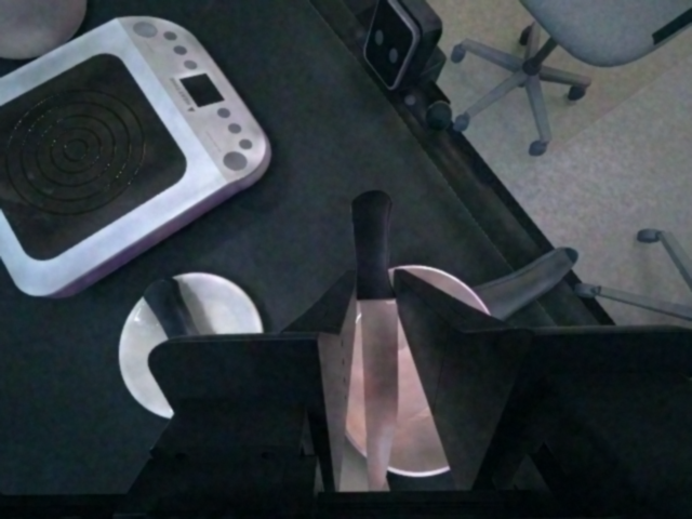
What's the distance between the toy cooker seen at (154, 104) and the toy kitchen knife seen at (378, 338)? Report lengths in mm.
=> About 211 mm
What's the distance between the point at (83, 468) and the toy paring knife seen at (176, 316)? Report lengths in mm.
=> About 127 mm
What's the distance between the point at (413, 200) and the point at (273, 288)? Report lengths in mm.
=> About 131 mm
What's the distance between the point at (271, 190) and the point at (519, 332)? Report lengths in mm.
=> About 187 mm
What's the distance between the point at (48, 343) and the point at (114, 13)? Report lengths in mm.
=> About 282 mm
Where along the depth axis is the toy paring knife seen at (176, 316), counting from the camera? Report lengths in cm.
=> About 15.5 cm
